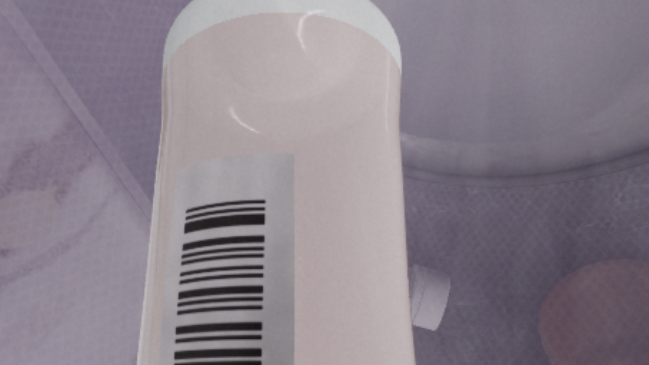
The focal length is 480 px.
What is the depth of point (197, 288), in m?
0.075
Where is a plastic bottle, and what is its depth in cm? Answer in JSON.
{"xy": [316, 309], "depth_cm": 7.2}
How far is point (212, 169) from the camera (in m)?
0.082
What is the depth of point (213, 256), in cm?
7.6
